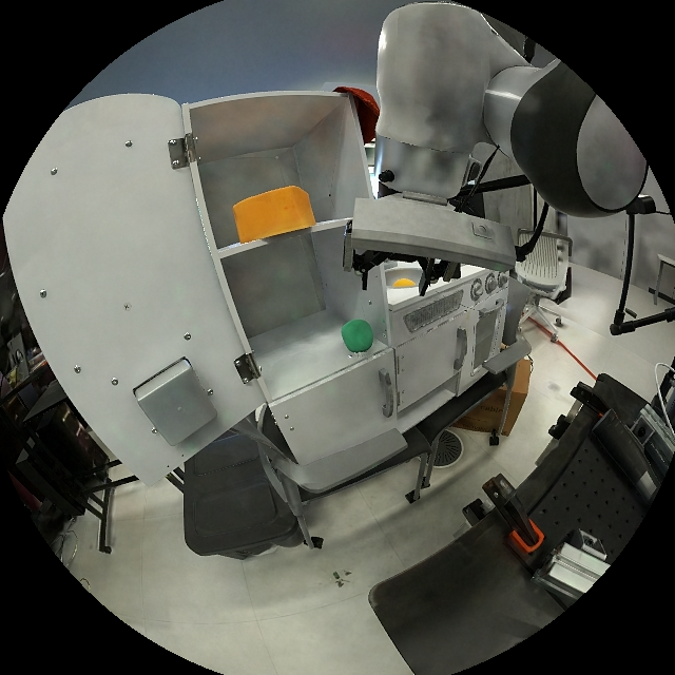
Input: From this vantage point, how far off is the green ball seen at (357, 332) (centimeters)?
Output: About 43.8 centimeters.
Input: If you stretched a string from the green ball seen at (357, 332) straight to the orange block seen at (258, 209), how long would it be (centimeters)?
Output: approx 26.4 centimeters
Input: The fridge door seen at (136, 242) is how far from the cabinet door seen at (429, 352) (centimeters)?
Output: They're about 56.2 centimeters apart.
